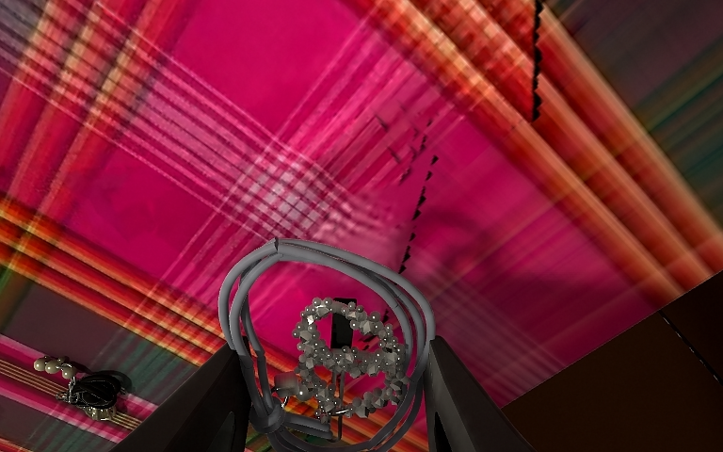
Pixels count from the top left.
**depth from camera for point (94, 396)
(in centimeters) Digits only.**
17.5

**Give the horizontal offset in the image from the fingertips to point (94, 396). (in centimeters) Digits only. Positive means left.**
10.9

